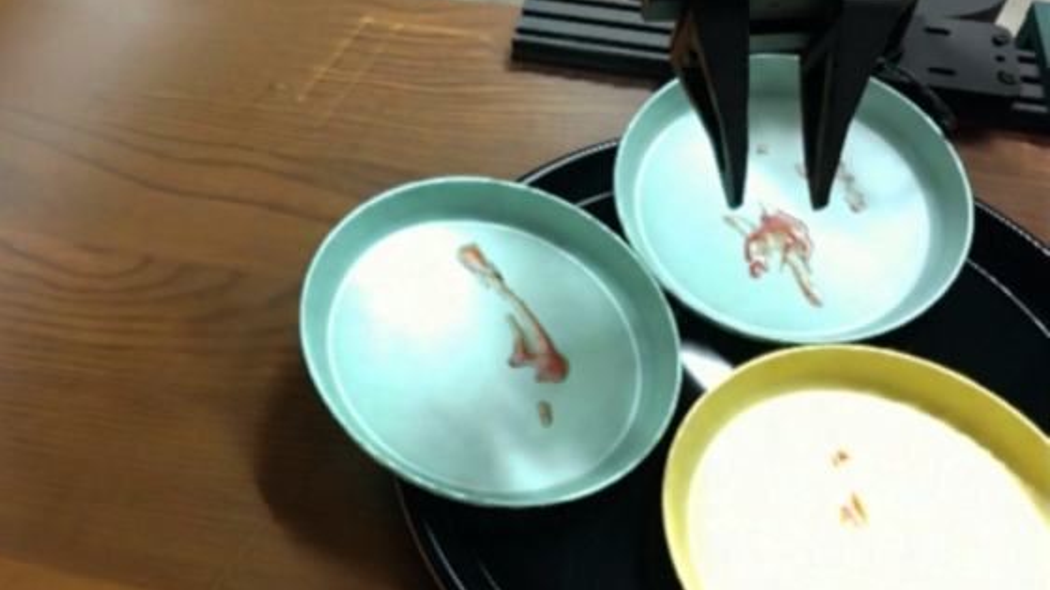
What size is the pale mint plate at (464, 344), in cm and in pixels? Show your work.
Actual span ≈ 18.5 cm
Edges: (302, 342), (679, 342)
Apparent span = 679 - 302 = 377 px
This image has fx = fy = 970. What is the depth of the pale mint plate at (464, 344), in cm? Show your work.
Distance = focal length * actual span / apparent span = 970 * 18.5 / 377 = 47.6 cm
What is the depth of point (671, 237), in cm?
52.6
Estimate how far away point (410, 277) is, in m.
0.491
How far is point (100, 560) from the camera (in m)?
0.432
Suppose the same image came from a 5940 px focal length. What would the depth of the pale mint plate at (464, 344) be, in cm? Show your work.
Distance = focal length * actual span / apparent span = 5940 * 18.5 / 377 = 291.5 cm
